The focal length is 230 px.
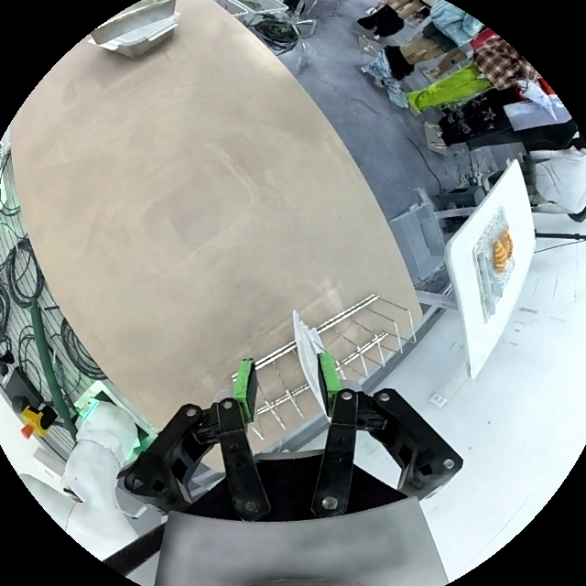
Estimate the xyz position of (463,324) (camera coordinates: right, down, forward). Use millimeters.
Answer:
(547, 101, 582)

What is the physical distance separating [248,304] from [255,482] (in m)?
0.30

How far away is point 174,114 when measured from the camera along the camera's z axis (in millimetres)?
263

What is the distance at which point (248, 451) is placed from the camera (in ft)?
0.24

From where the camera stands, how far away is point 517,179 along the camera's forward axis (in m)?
0.70

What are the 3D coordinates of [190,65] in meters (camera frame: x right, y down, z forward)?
(-0.195, -0.435, 0.245)

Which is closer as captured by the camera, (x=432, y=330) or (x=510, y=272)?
(x=510, y=272)

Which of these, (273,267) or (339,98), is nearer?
(273,267)

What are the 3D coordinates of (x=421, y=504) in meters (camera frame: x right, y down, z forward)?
(0.651, 1.072, 0.654)

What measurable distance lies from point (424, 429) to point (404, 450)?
0.02m

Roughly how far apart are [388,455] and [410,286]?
3.939 ft

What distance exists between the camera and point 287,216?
351 mm

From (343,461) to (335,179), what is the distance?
0.40 metres

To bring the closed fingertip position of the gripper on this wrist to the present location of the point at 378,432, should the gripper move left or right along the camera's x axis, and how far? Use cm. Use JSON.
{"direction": "right", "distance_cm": 4.9}

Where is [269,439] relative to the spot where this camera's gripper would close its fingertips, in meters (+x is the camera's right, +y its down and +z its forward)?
(-0.044, 0.248, 0.247)

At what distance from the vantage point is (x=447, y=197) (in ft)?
4.68

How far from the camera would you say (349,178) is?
1.229ft

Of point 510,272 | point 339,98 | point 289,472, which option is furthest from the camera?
point 339,98

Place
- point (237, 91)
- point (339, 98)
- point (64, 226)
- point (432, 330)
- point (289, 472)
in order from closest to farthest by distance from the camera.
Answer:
point (289, 472), point (64, 226), point (237, 91), point (339, 98), point (432, 330)

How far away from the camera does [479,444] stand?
0.72 meters

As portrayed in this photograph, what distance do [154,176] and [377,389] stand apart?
1.80 meters

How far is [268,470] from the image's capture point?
0.232 ft

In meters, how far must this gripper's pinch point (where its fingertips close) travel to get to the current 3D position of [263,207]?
0.27

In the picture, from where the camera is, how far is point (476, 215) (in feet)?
1.78

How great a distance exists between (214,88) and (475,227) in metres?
0.79

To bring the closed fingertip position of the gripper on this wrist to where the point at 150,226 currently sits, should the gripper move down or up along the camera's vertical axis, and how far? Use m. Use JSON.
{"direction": "up", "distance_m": 0.151}

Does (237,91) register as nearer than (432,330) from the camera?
Yes
